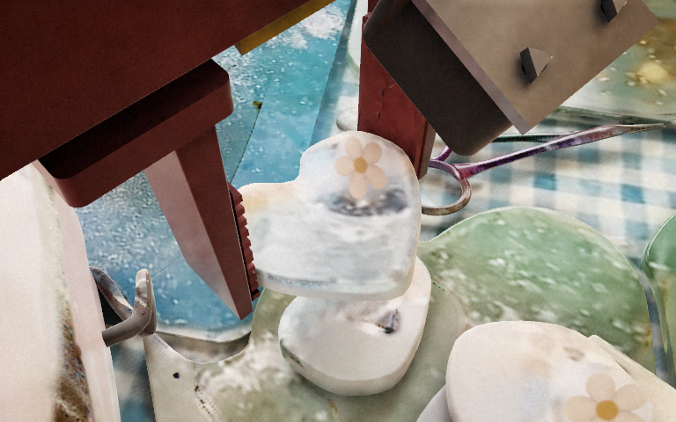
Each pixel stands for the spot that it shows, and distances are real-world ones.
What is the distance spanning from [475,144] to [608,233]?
15.8cm

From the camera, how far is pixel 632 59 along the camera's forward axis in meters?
0.27

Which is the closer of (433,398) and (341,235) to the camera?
(341,235)

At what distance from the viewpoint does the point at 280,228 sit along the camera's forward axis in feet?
0.53

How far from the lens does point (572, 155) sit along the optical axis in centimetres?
24.9

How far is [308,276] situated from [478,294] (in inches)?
2.94

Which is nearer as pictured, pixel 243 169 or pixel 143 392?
pixel 143 392

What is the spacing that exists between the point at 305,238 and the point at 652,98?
0.17m

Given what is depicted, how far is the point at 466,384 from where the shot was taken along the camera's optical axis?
17.5cm

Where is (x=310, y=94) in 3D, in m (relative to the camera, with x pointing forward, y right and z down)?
(0.262, -0.011, -0.045)

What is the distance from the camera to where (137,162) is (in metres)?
0.09

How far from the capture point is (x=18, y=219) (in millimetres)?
144

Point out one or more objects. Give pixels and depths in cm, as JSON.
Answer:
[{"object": "heart", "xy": [349, 236], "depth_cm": 15.7}]

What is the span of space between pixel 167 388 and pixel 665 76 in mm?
217

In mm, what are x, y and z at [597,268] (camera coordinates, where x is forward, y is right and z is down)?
(212, 81, 18)

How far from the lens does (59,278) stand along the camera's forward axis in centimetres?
14.0

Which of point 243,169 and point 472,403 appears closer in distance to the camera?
point 472,403

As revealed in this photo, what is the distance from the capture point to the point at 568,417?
170 mm
